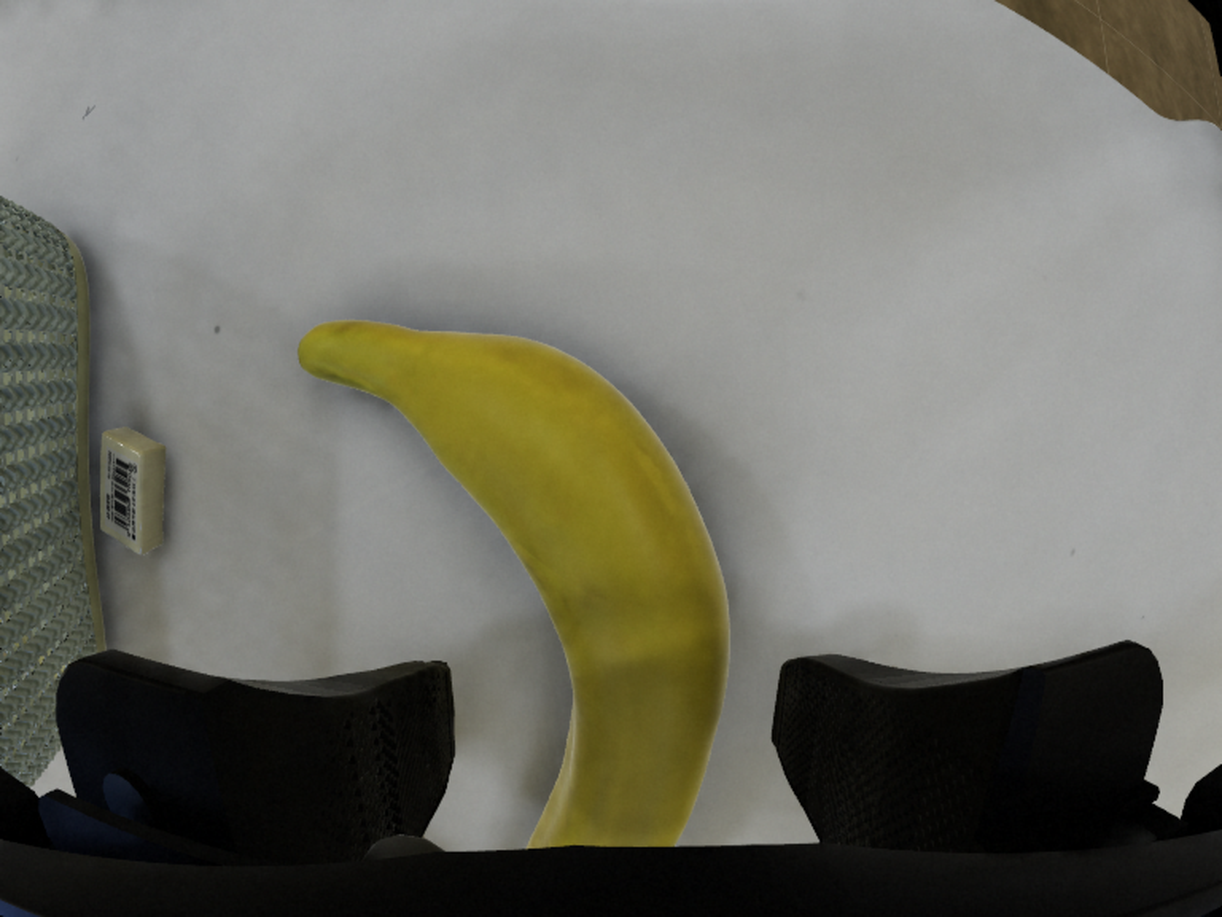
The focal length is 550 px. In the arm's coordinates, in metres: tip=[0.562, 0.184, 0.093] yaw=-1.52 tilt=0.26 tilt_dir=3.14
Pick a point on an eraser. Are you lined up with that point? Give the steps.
Eraser: pixel (120, 483)
Going straight down, the gripper lands at: (616, 642)
Error right in the image ≈ -0.142 m
Error up in the image ≈ 0.040 m
Image right, in the arm's axes = (cos(yaw), sin(yaw)) = (cos(-1.52), sin(-1.52)) = (0.051, -0.999)
Image up, in the arm's axes = (-sin(yaw), cos(yaw)) = (0.999, 0.051)
Move = error right * image right + error up * image up = -0.142 * (0.051, -0.999) + 0.040 * (0.999, 0.051) = (0.033, 0.144) m
Goal = tip + move = (0.562, 0.184) + (0.033, 0.144) = (0.595, 0.328) m
Distance to move = sqrt(0.033^2 + 0.144^2) = 0.148 m
Lined up (within 0.02 m)? 0.148 >= 0.02, so no
